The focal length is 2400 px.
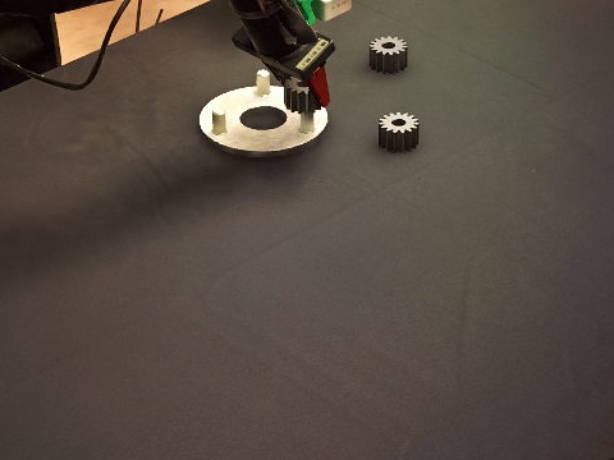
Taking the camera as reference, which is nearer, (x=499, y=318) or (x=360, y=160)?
(x=499, y=318)

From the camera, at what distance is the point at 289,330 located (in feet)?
7.41

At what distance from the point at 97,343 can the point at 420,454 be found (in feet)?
1.12

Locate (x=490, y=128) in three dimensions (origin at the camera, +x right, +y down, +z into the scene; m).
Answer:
(0.195, -0.108, 2.563)

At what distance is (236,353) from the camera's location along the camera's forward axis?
2228 mm

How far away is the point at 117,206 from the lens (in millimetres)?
2444

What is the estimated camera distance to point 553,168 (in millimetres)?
2494

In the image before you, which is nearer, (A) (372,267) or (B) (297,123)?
(A) (372,267)

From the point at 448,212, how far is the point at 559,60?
34.1 cm

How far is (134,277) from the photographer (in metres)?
2.33

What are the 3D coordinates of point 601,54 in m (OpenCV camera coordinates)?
(0.330, -0.197, 2.695)

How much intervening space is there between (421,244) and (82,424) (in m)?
0.42

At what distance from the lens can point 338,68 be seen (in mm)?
2677

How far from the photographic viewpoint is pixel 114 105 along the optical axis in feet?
8.58

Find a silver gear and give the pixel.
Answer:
(306, 104)

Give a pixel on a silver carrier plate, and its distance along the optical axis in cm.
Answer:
(238,137), 253.9 cm

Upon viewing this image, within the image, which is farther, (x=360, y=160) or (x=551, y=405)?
(x=360, y=160)

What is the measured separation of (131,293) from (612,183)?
1.698ft

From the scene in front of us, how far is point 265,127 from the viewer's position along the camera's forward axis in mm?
2572
